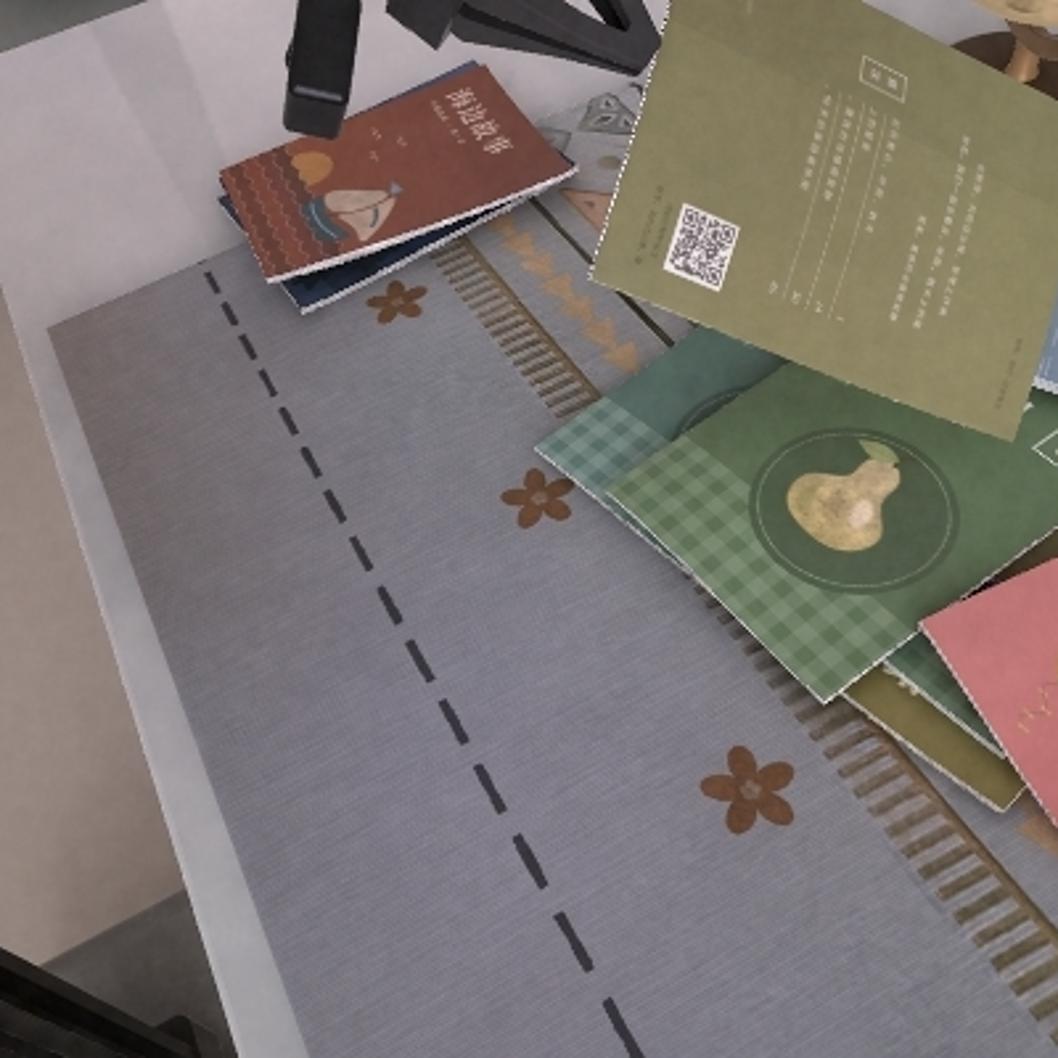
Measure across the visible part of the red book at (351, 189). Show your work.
Physical span ≈ 22.5 cm
Opposite edges: (246, 232), (528, 119)
Span in pixels = sqrt((528 - 246)^2 + (232 - 119)^2) = 304 px
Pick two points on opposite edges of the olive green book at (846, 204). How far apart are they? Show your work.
Physical span ≈ 16.5 cm
Opposite edges: (791, 359), (910, 26)
Span in pixels = sqrt((910 - 791)^2 + (359 - 26)^2) = 354 px
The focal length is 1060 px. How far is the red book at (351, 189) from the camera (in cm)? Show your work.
Distance = focal length * physical span / span in pixels = 1060 * 22.5 / 304 = 78.5 cm
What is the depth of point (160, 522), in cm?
63.1
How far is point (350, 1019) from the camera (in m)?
0.449
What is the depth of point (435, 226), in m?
0.724
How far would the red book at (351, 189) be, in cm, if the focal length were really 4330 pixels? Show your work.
Distance = focal length * physical span / span in pixels = 4330 * 22.5 / 304 = 320.5 cm
